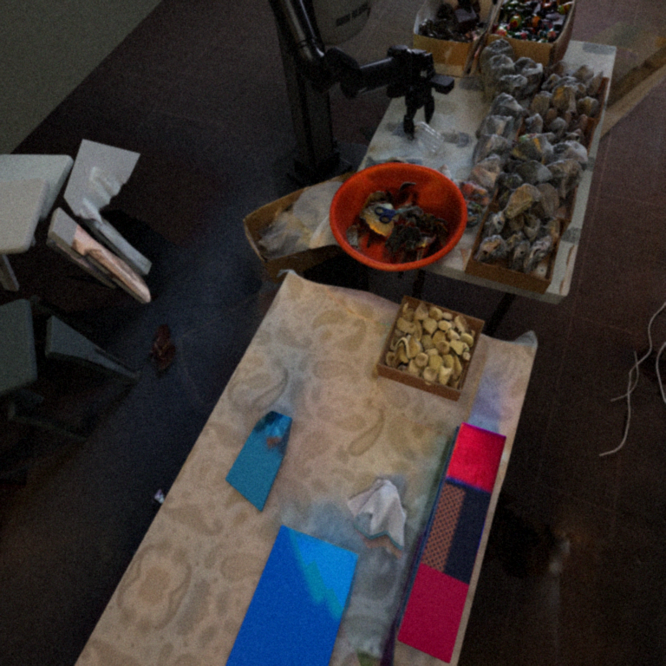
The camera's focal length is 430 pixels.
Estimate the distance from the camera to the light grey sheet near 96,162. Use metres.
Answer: roughly 1.9 metres
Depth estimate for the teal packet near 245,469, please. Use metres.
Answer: roughly 1.1 metres
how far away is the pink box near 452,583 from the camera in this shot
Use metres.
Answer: roughly 0.9 metres
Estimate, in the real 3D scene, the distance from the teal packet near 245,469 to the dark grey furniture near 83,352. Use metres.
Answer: roughly 1.0 metres
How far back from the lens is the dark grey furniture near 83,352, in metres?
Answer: roughly 1.7 metres
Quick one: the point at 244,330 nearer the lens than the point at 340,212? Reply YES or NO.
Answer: NO
